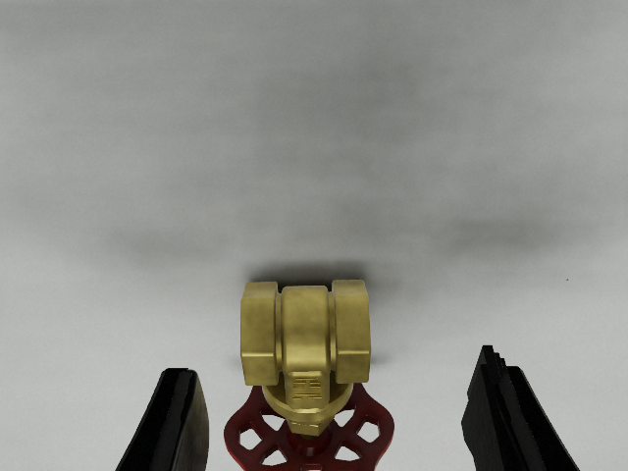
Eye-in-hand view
### How far laterally do the gripper fingers have to travel to be aligned with the brass gate valve, in cm?
left: 0.9 cm

### In this wrist-cam shot, is point (287, 371) right of the fingers?
nope

### How far off is point (526, 282) from the hand's fingertips, in cm?
7.0 cm

### Please report the distance between the lens and the brass gate valve. In cm, please.
15.0 cm

